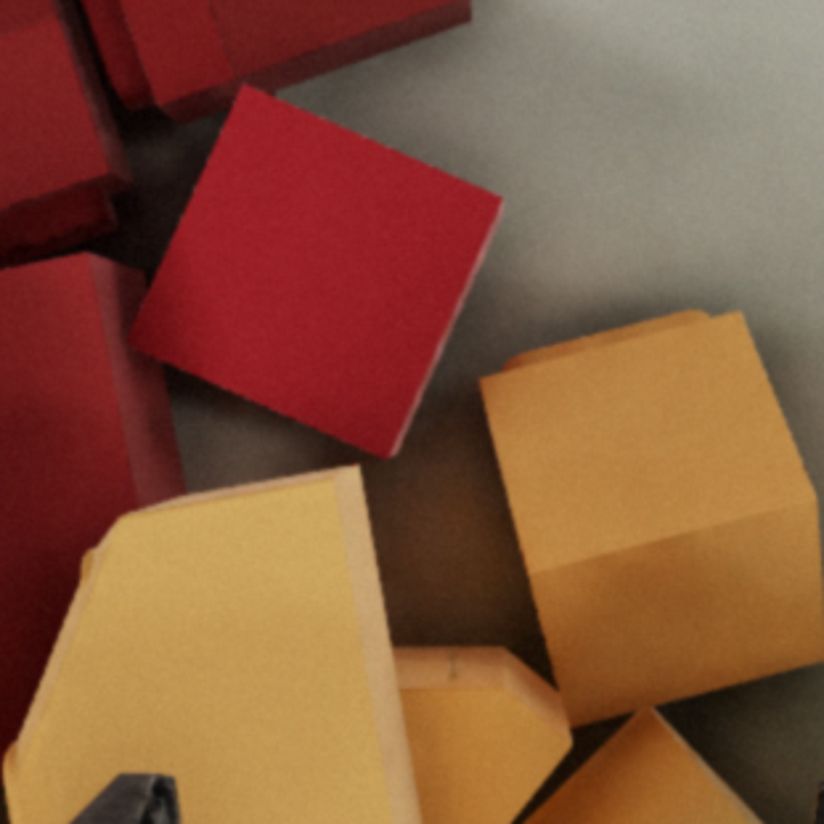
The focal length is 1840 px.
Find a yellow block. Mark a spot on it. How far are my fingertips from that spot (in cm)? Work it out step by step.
Where the fingertips would meet: at (496, 777), depth ≈ 12.6 cm
Yellow block: at (631, 446), depth ≈ 20.3 cm
Forward = object depth - fingertip depth = 20.3 - 12.6 = 7.7 cm
Right of the fingertips ≈ 1.4 cm
Down from the fingertips ≈ -1.5 cm
Total distance = sqrt(forward^2 + right^2 + down^2) = sqrt(7.7^2 + 1.4^2 + (-1.5)^2) = 8.0 cm
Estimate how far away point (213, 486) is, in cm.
22.5
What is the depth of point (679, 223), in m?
0.227
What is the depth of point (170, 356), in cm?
20.2
